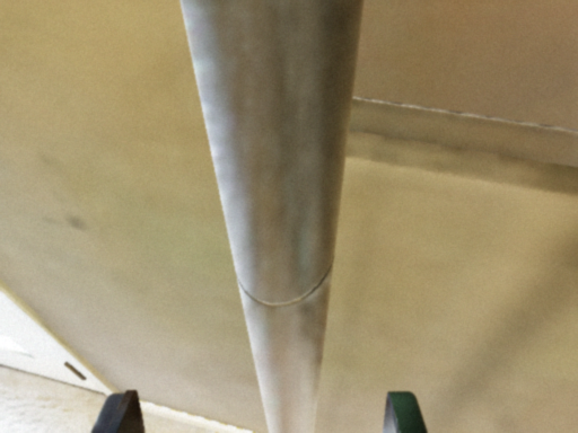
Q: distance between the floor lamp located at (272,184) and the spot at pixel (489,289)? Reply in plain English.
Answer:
Roughly 41.1 cm.
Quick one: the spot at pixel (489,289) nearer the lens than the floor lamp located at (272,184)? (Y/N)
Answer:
N
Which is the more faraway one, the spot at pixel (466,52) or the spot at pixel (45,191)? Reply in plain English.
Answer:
The spot at pixel (45,191) is the more distant one.
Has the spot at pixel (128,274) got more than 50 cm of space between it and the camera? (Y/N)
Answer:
Y
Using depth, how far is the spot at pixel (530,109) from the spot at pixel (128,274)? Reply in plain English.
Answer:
Around 49.3 cm, point to point.
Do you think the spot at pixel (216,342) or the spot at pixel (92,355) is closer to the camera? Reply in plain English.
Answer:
The spot at pixel (216,342) is nearer the lens.
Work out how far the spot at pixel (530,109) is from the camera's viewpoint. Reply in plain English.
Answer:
It's about 24.6 cm away.
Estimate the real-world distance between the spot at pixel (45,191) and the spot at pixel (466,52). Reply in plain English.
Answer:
My estimate is 41.2 cm.
